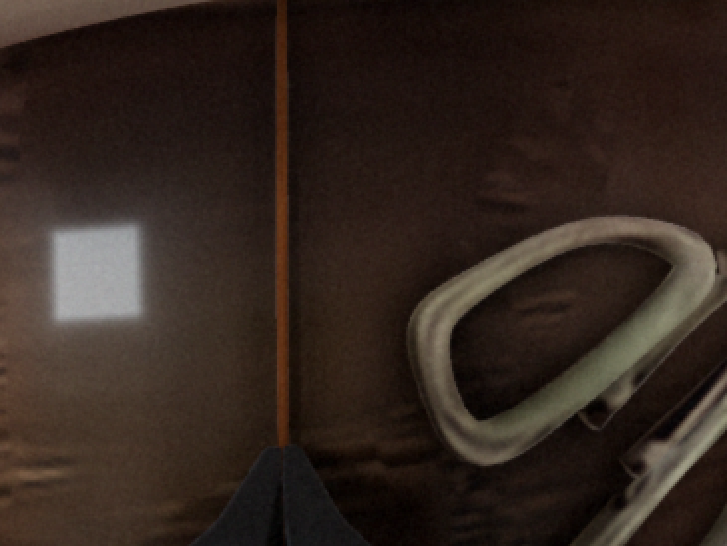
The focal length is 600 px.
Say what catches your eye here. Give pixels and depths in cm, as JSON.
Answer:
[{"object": "thin wooden skewer", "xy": [283, 136], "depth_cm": 12.1}]

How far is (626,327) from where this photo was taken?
4.88 inches

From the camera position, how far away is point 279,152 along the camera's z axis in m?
0.121

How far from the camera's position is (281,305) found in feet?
0.383

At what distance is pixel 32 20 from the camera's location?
98 millimetres
